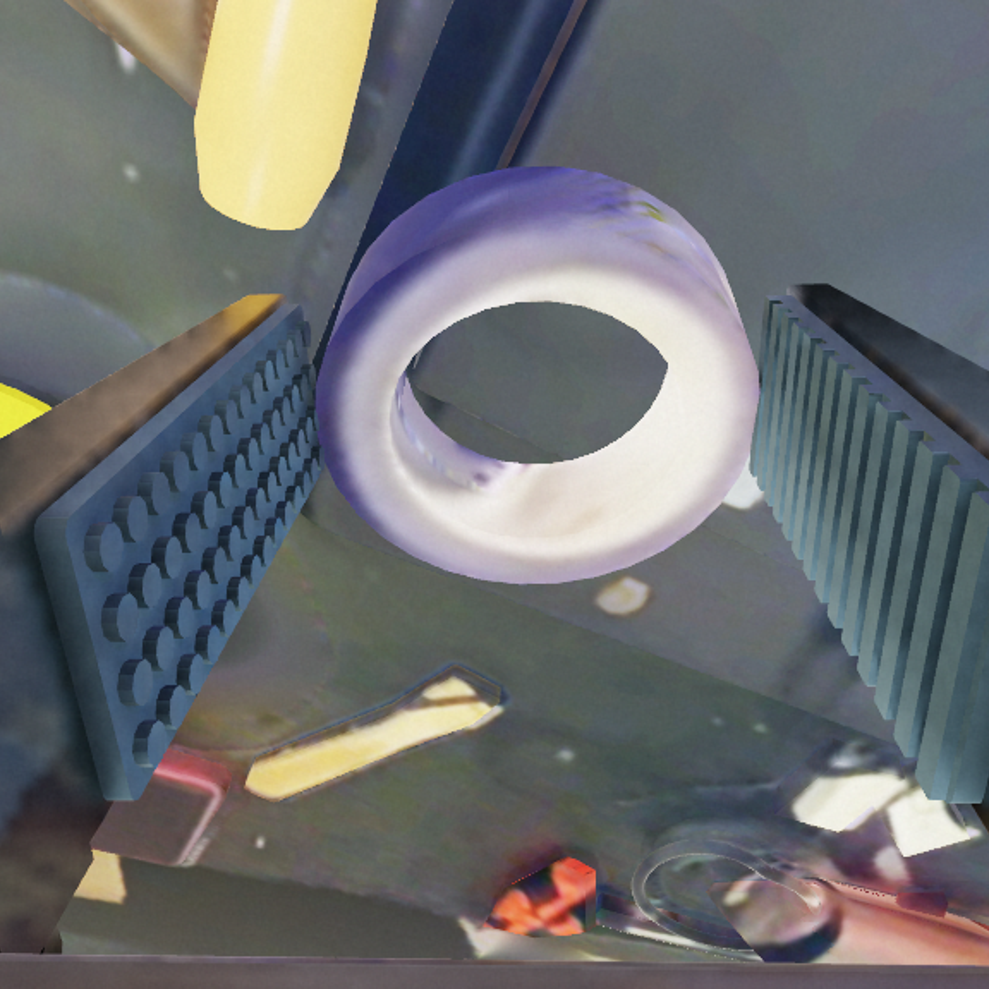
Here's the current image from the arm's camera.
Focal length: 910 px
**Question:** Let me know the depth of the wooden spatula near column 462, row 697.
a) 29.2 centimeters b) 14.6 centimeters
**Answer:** a

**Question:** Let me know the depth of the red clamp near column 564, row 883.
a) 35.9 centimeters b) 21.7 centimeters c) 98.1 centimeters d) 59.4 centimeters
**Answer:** a

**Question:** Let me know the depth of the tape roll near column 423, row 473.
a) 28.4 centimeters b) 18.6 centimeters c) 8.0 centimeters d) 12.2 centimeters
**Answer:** d

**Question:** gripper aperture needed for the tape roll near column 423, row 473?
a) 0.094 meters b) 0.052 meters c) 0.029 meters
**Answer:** b

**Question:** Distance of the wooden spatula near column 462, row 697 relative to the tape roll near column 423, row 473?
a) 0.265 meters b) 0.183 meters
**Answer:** b

